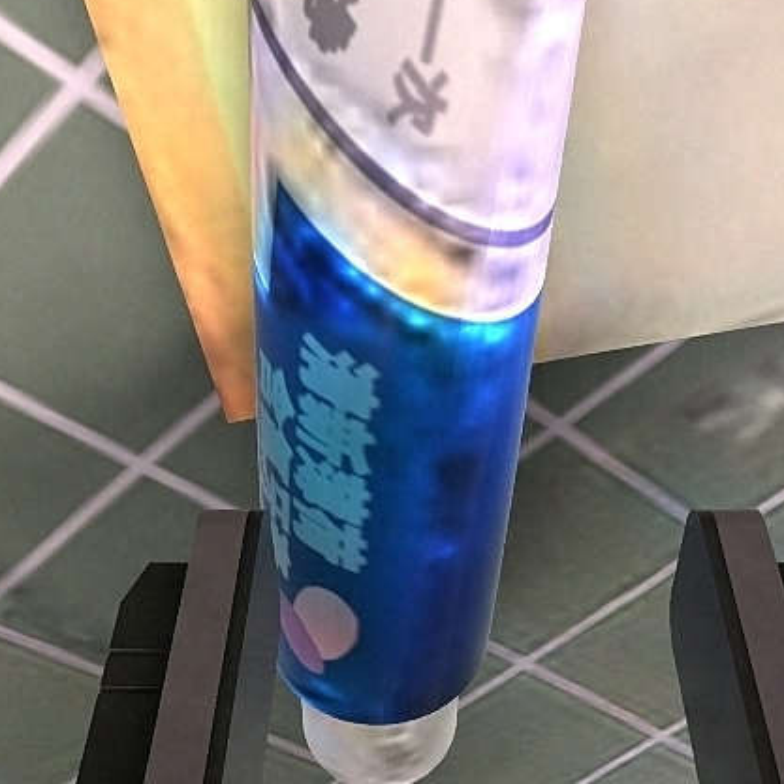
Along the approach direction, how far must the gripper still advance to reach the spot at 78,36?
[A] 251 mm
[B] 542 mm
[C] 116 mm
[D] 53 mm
D
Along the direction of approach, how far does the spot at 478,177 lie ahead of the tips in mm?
20 mm
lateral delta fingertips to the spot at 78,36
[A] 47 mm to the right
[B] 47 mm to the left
B
